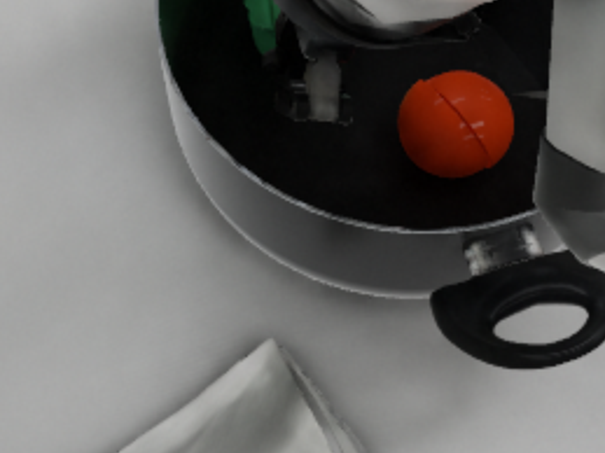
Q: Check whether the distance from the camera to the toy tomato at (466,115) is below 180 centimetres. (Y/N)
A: Y
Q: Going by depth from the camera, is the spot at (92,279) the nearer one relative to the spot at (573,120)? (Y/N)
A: N
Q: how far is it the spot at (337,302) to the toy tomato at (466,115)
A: 11.4 centimetres
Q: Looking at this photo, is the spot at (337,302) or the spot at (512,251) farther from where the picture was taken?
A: The spot at (337,302)
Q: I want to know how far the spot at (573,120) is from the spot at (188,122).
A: 25.5 centimetres
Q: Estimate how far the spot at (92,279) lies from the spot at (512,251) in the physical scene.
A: 22.3 centimetres
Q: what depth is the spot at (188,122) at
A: 66.4 centimetres
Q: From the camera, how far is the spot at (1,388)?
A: 70.7 centimetres
